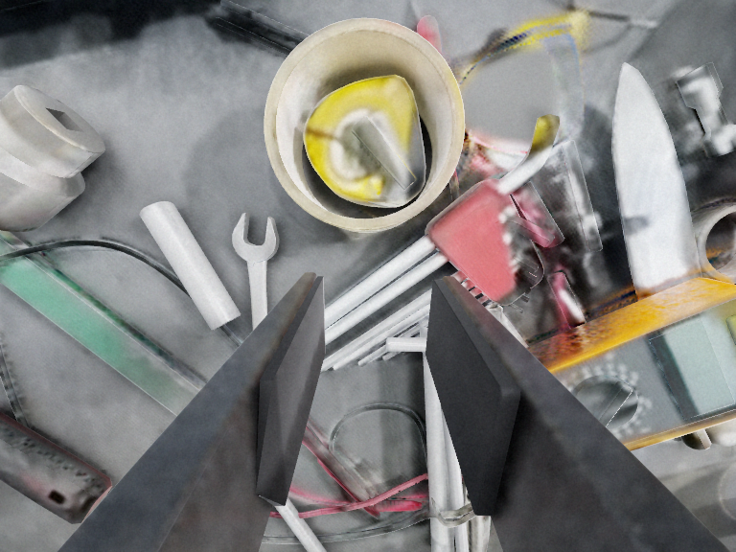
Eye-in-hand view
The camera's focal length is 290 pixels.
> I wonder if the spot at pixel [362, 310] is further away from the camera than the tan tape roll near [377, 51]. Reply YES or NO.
YES
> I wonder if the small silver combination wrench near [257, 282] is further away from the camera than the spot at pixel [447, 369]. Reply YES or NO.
YES
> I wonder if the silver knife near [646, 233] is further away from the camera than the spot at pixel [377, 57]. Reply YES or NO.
YES
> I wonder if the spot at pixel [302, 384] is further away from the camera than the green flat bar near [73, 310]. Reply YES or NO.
NO
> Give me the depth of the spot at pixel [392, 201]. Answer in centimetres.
15.3 cm
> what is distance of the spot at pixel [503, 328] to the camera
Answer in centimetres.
6.0 cm
